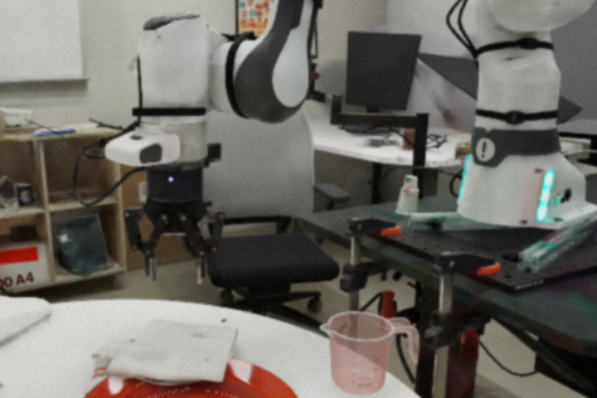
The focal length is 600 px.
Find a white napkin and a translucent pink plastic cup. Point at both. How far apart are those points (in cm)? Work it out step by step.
White napkin: at (155, 350), depth ≈ 80.2 cm
Translucent pink plastic cup: at (370, 352), depth ≈ 73.9 cm
Gap in the image plane ≈ 27.4 cm
Depth gap = 80.2 − 73.9 = 6.3 cm
Straight-line distance = √(gap in the image plane² + depth gap²) = √(27.4² + 6.3²) = 28.1 cm
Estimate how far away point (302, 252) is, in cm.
232.5
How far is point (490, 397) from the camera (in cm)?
205.7
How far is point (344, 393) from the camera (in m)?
0.772
